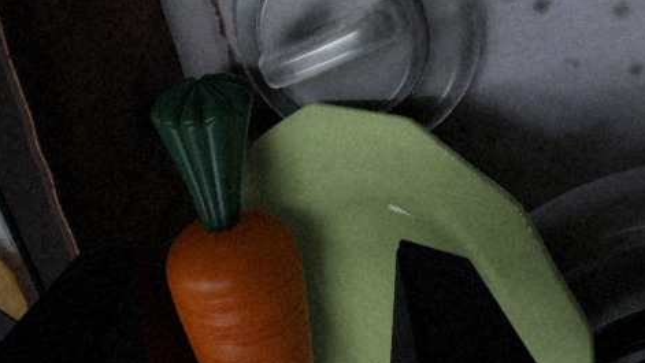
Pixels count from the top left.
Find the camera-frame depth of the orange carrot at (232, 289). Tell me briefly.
172 millimetres from the camera.
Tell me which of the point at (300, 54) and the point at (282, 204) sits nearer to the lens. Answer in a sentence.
The nearer one is the point at (300, 54).
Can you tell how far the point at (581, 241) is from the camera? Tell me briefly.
161 millimetres or so.
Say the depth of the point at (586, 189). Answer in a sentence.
That's 164 millimetres.
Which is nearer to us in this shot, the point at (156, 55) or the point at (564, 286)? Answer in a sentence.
The point at (564, 286) is closer.
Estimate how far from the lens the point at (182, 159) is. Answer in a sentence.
The camera is 168 millimetres from the point at (182, 159).
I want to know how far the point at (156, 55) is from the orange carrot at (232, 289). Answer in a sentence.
I get 54 millimetres.
